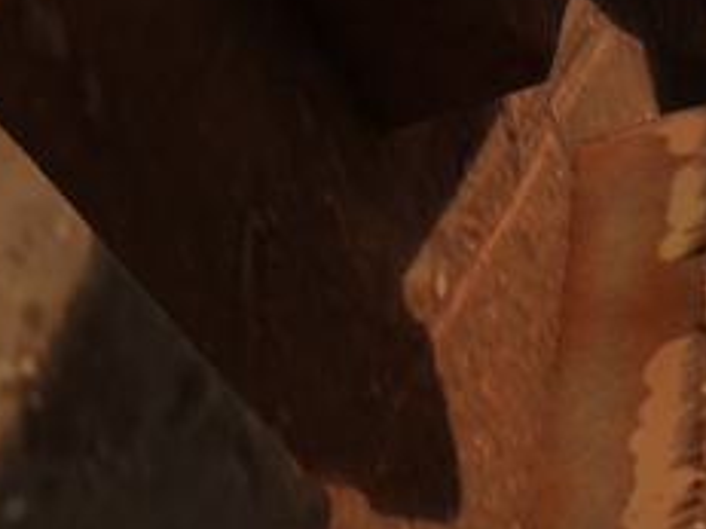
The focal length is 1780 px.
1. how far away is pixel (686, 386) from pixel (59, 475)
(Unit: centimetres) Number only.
26.2
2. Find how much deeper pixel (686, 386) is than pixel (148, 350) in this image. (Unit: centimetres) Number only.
21.0
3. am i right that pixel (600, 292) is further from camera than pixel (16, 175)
yes
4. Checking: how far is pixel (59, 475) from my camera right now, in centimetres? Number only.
22.7
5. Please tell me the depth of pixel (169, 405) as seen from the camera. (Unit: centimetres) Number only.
25.0
